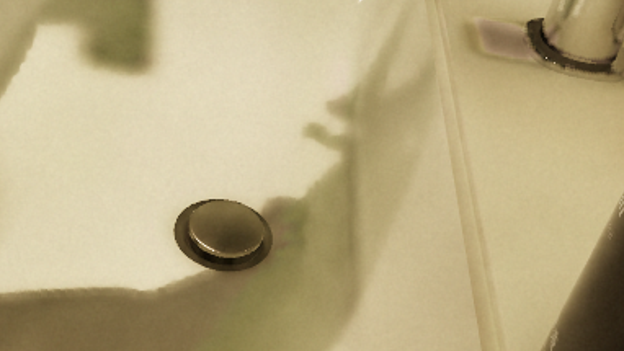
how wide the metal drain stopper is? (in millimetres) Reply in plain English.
The physical width of the metal drain stopper comes out to 63 mm.
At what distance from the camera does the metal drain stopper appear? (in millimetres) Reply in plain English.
The z-distance from the camera to the metal drain stopper is 516 mm.
